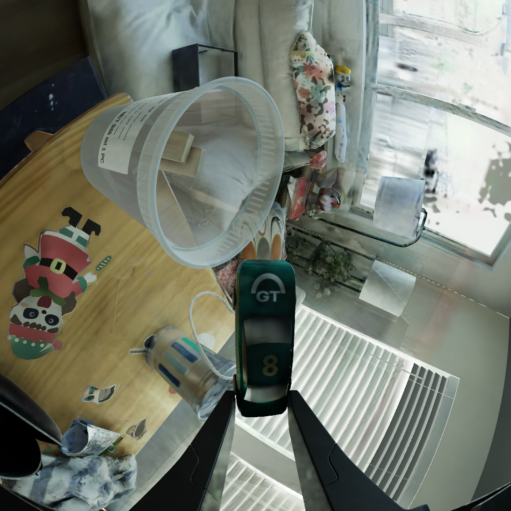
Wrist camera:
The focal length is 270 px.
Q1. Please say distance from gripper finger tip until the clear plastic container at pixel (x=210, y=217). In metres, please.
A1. 0.140

